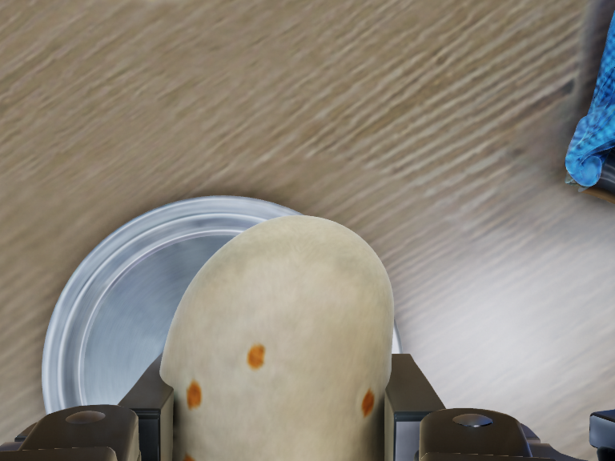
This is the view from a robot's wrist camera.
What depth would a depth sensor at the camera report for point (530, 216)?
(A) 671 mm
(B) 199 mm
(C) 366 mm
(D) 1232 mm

(B)

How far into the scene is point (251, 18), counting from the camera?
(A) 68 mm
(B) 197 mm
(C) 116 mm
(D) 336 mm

(B)

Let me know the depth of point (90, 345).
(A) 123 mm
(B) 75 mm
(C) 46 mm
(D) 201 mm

(D)

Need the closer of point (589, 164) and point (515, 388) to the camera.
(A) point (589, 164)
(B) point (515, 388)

(A)

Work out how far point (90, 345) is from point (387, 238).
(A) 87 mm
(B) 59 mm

(A)

